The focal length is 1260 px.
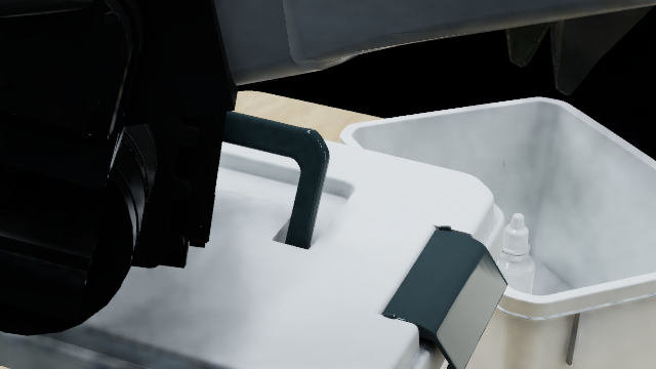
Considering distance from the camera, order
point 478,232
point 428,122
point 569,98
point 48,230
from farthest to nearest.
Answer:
point 569,98 → point 428,122 → point 478,232 → point 48,230

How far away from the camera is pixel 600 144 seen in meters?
0.85

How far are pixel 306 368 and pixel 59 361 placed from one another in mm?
99

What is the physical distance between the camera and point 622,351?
2.319 feet

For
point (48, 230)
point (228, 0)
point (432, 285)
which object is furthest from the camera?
point (432, 285)

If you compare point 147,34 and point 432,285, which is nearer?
point 147,34

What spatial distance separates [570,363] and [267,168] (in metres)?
0.22

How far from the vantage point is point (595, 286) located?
26.43 inches

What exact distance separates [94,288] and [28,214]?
0.03 metres

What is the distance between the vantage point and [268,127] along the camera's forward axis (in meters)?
0.54

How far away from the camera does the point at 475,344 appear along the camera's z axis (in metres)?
0.50

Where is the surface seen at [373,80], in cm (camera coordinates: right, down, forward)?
(8.0, -18.2, 221.0)

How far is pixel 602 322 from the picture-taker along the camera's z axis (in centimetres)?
68.8

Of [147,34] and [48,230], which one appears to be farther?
[48,230]

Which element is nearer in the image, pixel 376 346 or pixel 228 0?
pixel 228 0

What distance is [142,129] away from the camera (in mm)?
428

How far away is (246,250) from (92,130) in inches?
8.82

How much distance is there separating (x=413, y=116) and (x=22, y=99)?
57.4cm

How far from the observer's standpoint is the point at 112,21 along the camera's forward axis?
29.0 cm

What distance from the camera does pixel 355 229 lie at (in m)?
0.54

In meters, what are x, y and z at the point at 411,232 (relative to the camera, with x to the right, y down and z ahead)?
(0.036, 0.020, 0.538)

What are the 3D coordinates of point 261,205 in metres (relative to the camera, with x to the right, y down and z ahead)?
(-0.029, 0.009, 0.553)

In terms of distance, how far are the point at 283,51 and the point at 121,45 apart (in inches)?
1.63
